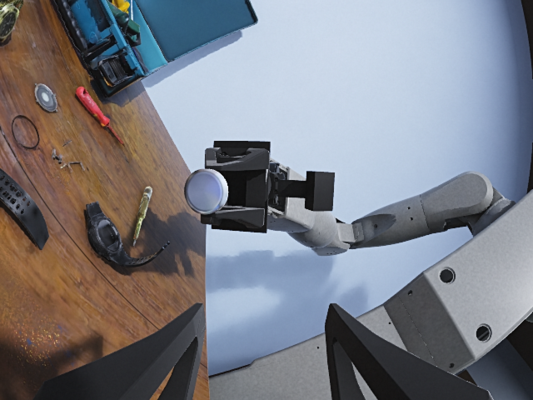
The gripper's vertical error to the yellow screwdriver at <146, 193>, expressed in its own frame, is 4.8 cm down.
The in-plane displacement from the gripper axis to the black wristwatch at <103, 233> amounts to 18.9 cm left and 4.4 cm down.
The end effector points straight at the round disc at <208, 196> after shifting 4.5 cm left and 1.8 cm up.
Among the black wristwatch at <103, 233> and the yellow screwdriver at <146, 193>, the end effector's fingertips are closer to the black wristwatch.
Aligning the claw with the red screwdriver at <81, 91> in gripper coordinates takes 27.3 cm left and 12.9 cm up.
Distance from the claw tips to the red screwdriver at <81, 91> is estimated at 39.3 cm.
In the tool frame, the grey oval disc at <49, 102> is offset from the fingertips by 27.2 cm left, 11.5 cm up and 18.1 cm forward.
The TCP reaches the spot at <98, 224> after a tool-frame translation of 18.6 cm left, 2.8 cm down and 14.4 cm forward.
